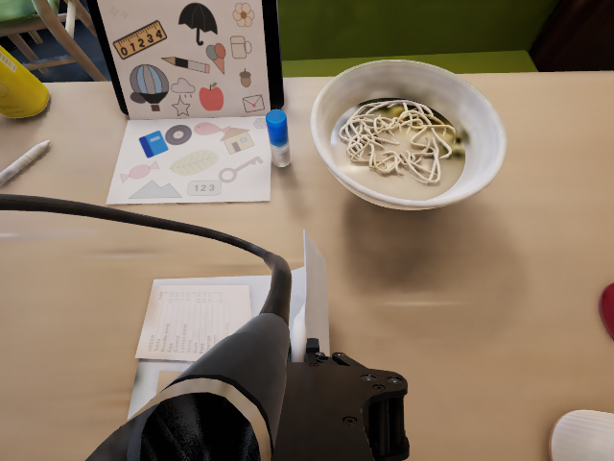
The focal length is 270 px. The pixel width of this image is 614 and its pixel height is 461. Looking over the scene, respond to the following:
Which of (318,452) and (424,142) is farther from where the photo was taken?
(424,142)

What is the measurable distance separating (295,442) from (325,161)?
235 mm

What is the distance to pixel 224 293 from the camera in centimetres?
31.3

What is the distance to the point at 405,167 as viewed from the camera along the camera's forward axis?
1.017 feet

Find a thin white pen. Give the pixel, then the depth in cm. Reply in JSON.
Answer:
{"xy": [4, 178], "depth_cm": 37.7}

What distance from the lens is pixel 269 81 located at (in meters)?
0.415

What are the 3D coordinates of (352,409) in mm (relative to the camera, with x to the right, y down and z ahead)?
(15, 59, 90)

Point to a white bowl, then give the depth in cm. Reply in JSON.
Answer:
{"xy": [402, 150], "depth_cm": 32.2}

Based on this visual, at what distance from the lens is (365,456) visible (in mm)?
69

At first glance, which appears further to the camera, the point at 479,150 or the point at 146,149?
the point at 146,149

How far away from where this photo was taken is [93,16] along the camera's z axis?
37.2cm

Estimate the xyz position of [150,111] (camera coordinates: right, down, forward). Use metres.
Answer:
(-0.242, -0.183, 0.423)

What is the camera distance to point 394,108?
35.0 cm

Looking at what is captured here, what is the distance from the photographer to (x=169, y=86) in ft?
1.343

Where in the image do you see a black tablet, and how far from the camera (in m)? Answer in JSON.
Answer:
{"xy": [277, 93], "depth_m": 0.423}

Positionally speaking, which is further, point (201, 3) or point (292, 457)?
point (201, 3)

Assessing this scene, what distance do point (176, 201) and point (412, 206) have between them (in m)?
0.296

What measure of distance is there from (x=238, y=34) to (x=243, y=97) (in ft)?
0.263

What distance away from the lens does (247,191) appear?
0.373 m

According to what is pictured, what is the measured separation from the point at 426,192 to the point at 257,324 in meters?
0.302

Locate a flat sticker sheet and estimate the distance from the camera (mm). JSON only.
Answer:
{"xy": [218, 173], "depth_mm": 386}
